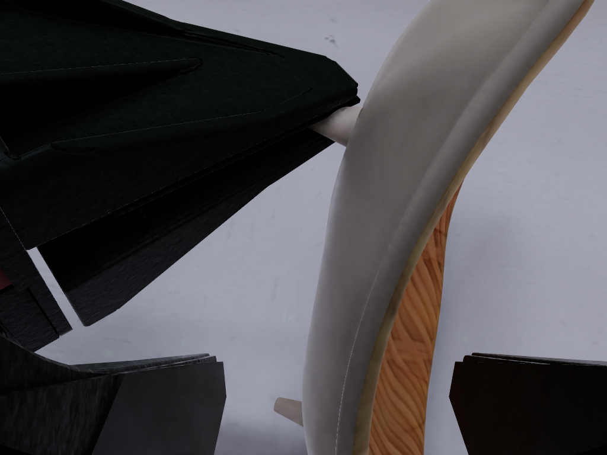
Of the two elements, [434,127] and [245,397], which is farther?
[245,397]

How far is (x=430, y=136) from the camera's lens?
95 mm

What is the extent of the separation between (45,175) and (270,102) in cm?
5.2

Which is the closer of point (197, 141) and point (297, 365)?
point (197, 141)

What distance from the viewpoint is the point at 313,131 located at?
14.8cm

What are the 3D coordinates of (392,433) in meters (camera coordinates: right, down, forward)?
(0.034, 0.078, 0.237)

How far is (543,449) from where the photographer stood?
83mm

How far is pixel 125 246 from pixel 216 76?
42 millimetres

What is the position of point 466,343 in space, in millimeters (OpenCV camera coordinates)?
(79, 56, 301)

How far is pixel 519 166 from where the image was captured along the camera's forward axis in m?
0.351

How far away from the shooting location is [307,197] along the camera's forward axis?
35.2 centimetres

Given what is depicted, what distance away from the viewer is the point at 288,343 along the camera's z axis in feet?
1.012

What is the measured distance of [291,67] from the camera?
14.2cm

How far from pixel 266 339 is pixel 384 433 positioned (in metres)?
0.093

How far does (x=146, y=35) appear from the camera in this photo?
0.141m

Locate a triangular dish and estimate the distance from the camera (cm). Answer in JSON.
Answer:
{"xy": [350, 412], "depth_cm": 9.8}

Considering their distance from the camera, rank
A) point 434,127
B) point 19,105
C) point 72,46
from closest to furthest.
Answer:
1. point 434,127
2. point 19,105
3. point 72,46

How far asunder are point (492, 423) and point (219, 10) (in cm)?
39.5
